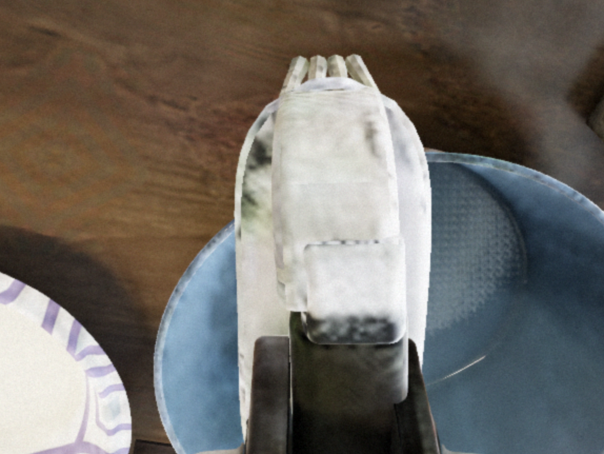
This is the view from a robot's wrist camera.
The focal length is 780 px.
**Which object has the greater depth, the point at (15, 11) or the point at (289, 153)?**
The point at (15, 11).

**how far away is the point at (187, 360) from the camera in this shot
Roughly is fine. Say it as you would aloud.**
Twenty-nine centimetres.

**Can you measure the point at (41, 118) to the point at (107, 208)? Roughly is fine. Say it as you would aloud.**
Four centimetres.

